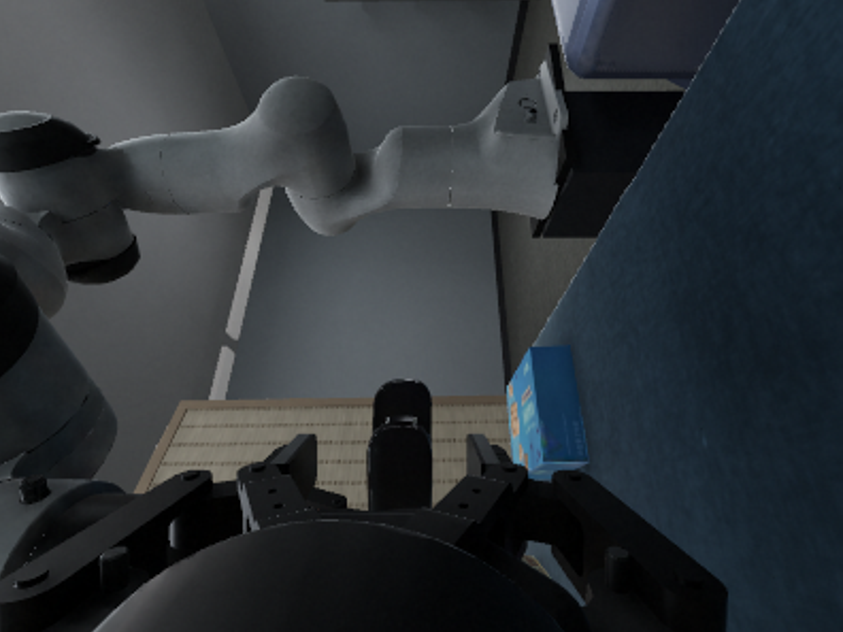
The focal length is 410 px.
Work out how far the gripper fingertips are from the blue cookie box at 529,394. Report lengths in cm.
The distance separating the blue cookie box at 529,394 from the fingertips is 36.6 cm.
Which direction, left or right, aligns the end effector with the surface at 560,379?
With the gripper as reference, the surface at 560,379 sits to the right.
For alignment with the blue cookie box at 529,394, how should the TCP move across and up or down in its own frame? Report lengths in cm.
To line the gripper up with the blue cookie box at 529,394 in its own frame, it should move 14.8 cm to the right and 4.4 cm down.
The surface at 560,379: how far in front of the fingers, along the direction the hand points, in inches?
The along-axis distance from the fingertips to the surface at 560,379 works out to 12.2 in.
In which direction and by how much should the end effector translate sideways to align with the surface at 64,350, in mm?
To be in line with the surface at 64,350, the fingertips should slide 217 mm to the left.
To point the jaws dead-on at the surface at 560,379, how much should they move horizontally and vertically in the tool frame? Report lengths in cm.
Aligning the claw with the surface at 560,379 in gripper coordinates takes 18.0 cm to the right and 2.2 cm down.
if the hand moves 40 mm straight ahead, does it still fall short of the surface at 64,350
yep
